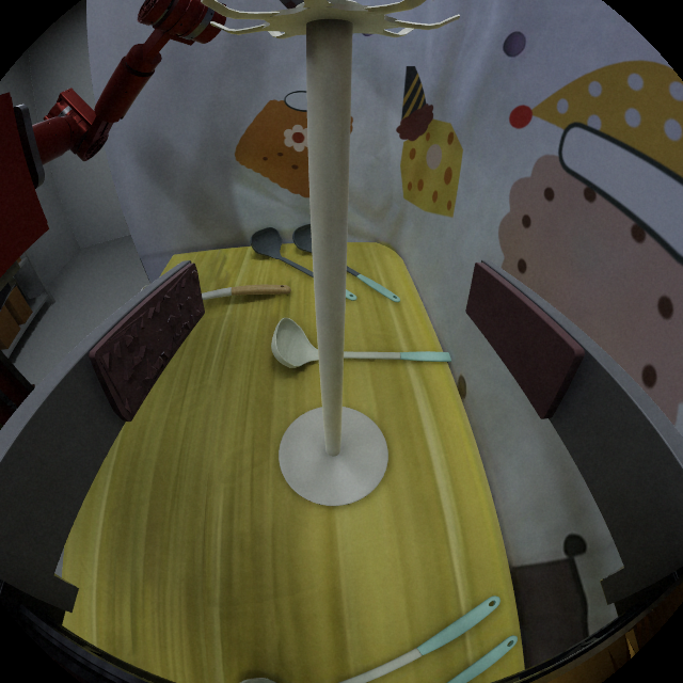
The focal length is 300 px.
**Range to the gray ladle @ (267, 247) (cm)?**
Close to 70.6 cm.

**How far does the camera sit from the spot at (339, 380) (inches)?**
9.2 in, roughly.

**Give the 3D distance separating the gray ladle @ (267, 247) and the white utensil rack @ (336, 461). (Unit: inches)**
22.0 in or so.

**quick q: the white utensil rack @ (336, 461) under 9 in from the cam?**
No.

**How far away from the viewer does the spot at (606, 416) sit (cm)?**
3.8 cm.

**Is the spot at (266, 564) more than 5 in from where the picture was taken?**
Yes.

